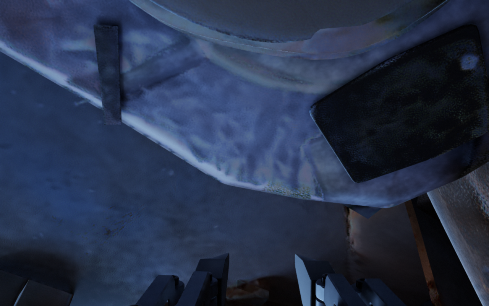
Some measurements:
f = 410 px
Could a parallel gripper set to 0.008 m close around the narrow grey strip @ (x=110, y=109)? Nope.
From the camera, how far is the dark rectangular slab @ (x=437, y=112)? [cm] About 37.5 cm.
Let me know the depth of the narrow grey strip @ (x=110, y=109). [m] About 0.382 m.
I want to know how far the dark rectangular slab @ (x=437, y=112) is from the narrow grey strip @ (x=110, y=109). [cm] About 30.2 cm.
